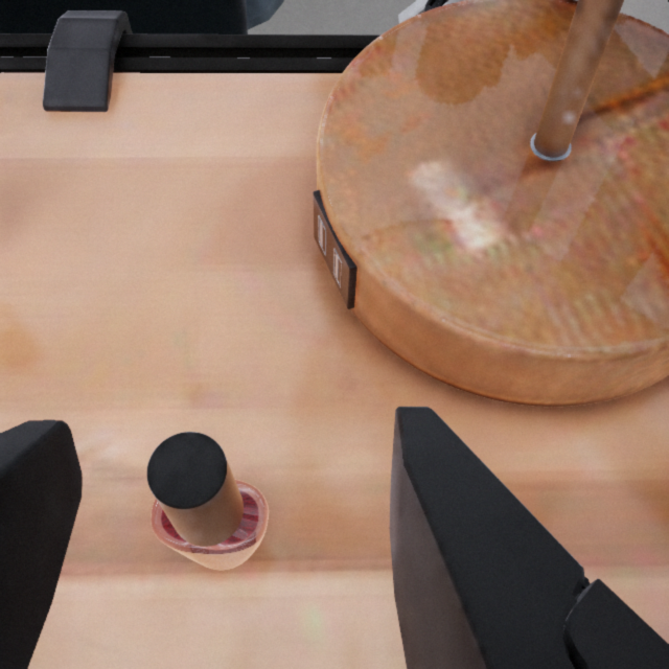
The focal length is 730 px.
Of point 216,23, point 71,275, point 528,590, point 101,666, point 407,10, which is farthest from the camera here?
point 216,23

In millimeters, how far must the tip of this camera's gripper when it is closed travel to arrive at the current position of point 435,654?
38

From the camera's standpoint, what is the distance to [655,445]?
0.21 m

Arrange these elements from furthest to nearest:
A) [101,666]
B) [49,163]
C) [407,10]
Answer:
[407,10] → [49,163] → [101,666]

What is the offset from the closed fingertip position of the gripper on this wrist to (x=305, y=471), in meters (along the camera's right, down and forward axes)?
(0.004, 0.025, 0.114)

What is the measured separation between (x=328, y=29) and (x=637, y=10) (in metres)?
0.65

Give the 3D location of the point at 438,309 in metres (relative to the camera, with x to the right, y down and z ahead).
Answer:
(0.027, -0.006, 0.187)

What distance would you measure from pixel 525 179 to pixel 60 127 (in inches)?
6.45

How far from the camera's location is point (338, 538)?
194 millimetres

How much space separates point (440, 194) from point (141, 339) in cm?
9.8

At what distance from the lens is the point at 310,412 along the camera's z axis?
0.21 meters

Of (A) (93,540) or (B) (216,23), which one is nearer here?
(A) (93,540)

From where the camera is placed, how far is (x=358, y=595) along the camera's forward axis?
18.7cm

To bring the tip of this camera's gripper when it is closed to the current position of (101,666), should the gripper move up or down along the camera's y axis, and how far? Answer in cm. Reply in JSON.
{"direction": "down", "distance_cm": 6.8}

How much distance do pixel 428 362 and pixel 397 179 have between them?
0.05 meters

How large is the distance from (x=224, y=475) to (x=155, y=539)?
0.221 ft

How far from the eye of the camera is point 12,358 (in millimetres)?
217

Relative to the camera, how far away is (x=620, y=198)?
0.673ft

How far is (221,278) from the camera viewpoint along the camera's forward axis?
0.23 metres

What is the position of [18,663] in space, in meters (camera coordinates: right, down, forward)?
(-0.031, 0.032, 0.072)

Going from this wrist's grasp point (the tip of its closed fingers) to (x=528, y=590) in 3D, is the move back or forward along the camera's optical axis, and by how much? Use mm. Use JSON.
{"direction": "back", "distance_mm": 37}

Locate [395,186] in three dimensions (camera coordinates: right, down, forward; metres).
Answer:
(0.017, -0.042, 0.206)

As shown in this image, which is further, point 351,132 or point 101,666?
point 351,132

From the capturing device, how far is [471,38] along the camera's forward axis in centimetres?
23.5

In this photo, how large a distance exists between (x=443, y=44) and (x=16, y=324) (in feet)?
0.53

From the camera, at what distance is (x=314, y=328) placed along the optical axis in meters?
0.22
